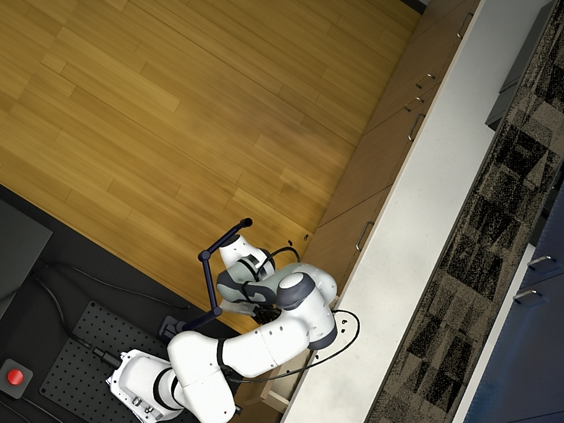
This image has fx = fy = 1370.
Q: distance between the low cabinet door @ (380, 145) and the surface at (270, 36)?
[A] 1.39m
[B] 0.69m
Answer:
B
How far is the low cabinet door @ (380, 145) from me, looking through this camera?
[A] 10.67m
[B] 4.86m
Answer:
B
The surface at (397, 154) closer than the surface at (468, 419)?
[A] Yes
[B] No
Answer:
B
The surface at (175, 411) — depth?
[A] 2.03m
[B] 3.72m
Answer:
B
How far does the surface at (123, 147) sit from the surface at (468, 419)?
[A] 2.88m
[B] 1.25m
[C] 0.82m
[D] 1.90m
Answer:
D
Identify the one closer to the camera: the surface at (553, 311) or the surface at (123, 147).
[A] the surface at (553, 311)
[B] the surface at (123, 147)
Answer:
A
